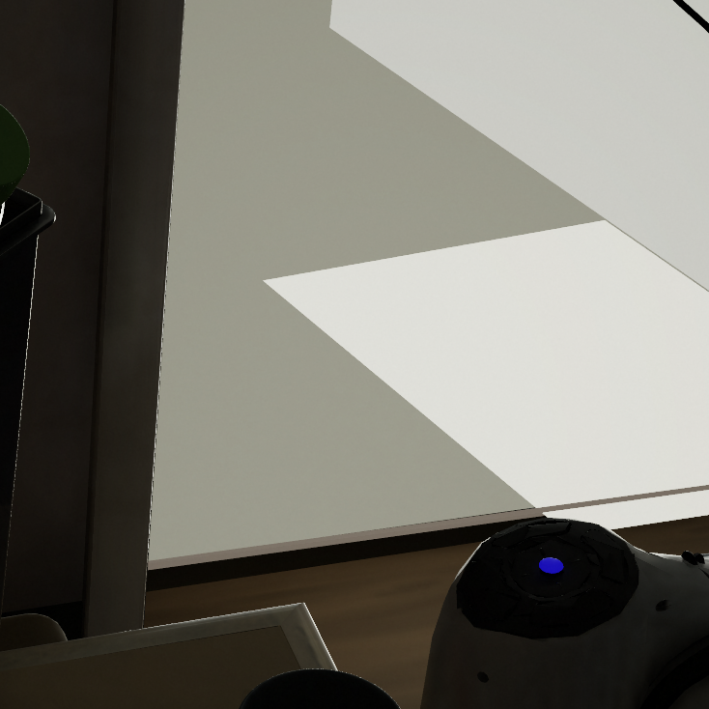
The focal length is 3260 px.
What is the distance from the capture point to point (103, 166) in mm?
2589

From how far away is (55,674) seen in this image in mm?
1811

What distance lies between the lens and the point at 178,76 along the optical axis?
2545mm

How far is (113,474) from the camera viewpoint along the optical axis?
2.77m

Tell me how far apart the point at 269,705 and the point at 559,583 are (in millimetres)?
447

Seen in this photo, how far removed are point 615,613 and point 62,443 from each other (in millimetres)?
1518

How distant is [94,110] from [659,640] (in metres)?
1.33

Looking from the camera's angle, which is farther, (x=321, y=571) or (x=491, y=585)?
(x=321, y=571)

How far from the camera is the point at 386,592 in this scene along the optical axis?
3084 mm

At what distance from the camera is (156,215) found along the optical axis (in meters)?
2.62

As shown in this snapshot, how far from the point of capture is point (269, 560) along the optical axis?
3.15m

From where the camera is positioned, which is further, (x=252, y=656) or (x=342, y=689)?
(x=252, y=656)

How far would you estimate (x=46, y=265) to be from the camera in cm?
262.9

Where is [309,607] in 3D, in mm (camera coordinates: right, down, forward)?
(-42, 237, 3058)

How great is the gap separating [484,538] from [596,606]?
76.43 inches

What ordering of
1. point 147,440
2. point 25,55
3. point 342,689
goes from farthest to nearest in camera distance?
point 147,440, point 25,55, point 342,689

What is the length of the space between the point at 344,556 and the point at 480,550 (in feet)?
6.13

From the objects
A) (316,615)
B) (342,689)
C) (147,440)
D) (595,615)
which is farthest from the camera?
(316,615)

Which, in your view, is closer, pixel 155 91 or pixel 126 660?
pixel 126 660

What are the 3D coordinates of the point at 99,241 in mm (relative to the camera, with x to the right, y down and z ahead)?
(-205, -91, 2632)

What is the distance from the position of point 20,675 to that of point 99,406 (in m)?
0.92

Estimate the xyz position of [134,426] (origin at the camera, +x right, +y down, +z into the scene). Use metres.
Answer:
(-0.185, 0.060, 2.743)

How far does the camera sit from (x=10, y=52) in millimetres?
2497
